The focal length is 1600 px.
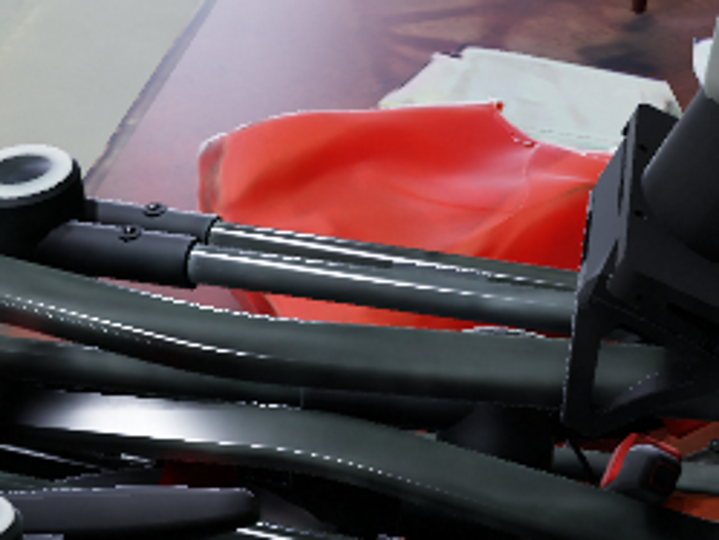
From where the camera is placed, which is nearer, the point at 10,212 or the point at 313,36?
the point at 10,212

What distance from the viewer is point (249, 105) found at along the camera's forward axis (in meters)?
1.646

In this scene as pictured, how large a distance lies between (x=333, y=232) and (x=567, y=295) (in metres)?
0.628

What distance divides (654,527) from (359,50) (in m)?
1.204

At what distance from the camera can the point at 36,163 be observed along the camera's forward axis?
0.714 m

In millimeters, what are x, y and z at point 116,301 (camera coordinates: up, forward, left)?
(-13, 634, 96)

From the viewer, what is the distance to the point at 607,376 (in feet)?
1.922

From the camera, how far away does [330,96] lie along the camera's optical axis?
66.07 inches

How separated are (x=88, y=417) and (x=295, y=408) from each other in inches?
3.68

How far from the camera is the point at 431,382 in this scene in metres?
0.595

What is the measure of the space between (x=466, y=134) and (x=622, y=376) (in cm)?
82.0

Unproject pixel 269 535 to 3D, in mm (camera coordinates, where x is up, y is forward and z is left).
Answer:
(-109, 654, 37)

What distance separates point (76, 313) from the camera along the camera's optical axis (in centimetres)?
63.0

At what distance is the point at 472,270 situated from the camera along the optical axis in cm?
66.2

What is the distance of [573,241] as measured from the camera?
4.144ft

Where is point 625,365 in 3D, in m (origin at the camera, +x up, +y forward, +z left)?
(-0.035, 0.590, -0.098)

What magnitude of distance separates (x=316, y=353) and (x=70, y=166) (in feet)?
0.568

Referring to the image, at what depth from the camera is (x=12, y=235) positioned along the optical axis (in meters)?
0.699

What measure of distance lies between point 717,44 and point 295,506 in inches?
11.92
